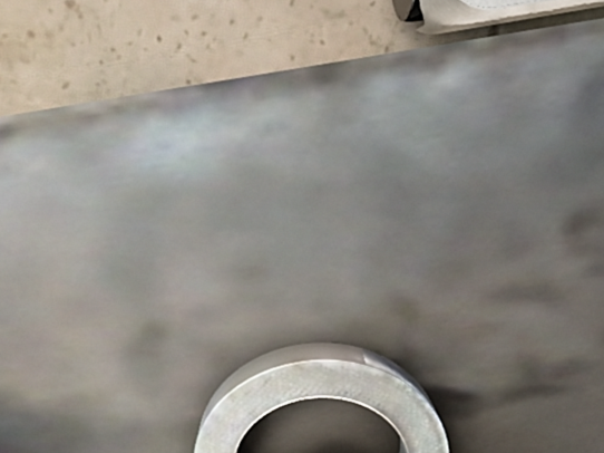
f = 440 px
From this vantage point, how far off is the spot at (125,115)? Give it in cm.
12.3 centimeters.

How far apart, point to point, are the spot at (517,331) and the spot at (581,107)? Give it in cm.
Looks like 7.1 centimeters.

What's the depth to the spot at (247,343)? Give it in cm.
Somewhere near 14.5 centimeters.

What depth would a depth sensor at the camera report for the spot at (517,331)? Give it in cm.
Roughly 14.8 centimeters from the viewpoint.

Estimate the camera's range to the spot at (206,282). Give it in cm.
13.8 centimeters, roughly.

Compare the spot at (581,107) with the spot at (591,410): which one is closer to the camera?
Pretty sure it's the spot at (581,107).

